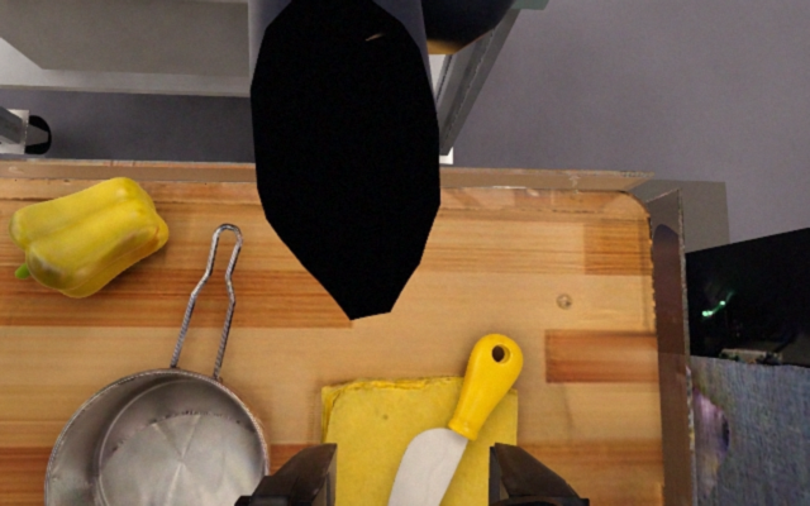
lateral correction for the yellow bell pepper: left: 0.159 m
Fingers up or down in cam image for the yellow bell pepper: up
tool-frame up/down offset to point (122, 195): up: 0.106 m
up-down alignment to point (414, 471), tool frame: down: 0.033 m
EE-frame delta to point (18, 227): left: 0.176 m, up: 0.090 m, forward: 0.046 m
gripper lateral delta to the silver metal pot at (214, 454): left: 0.102 m
